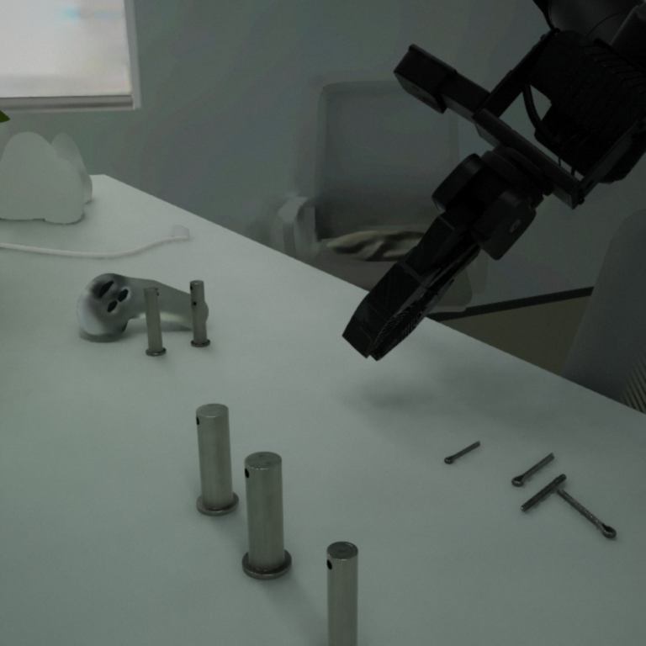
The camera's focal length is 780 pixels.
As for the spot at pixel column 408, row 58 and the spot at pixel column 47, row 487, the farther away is the spot at pixel column 408, row 58.
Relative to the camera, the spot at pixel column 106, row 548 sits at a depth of 44 centimeters.
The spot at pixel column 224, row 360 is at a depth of 73 centimeters.
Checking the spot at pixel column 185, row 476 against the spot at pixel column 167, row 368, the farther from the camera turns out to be the spot at pixel column 167, row 368.
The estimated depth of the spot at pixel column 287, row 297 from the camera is 92 centimeters.
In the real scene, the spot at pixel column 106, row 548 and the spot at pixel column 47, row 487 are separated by 9 centimeters, point to point.
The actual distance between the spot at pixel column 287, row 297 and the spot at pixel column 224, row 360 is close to 21 centimeters.
